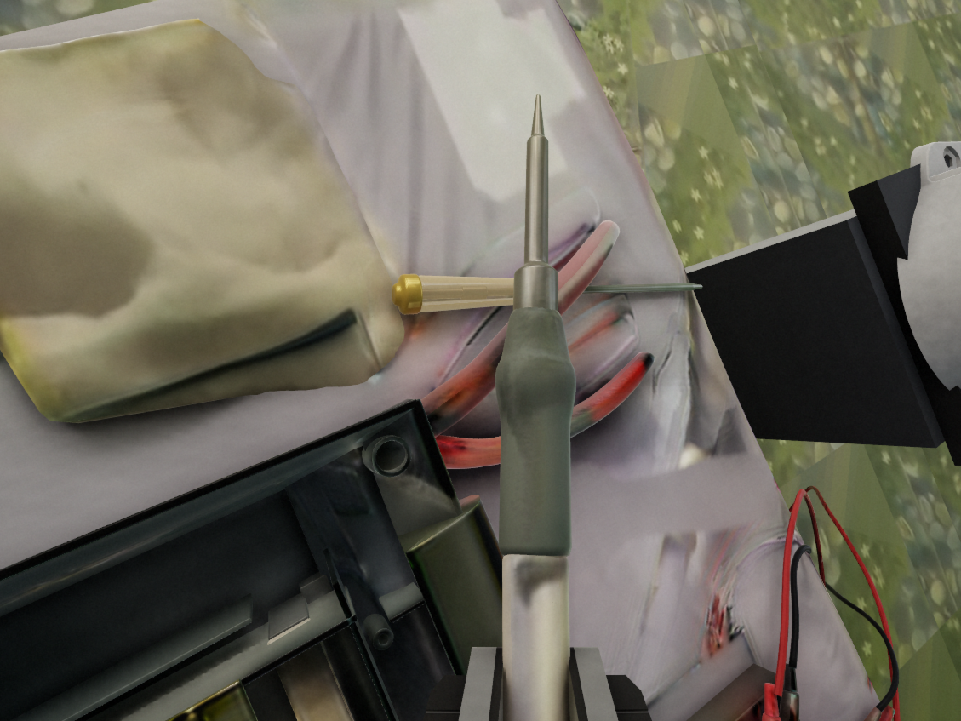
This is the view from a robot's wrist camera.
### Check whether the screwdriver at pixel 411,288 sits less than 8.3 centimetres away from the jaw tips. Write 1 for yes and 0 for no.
0

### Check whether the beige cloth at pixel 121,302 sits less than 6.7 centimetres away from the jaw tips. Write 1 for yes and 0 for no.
0

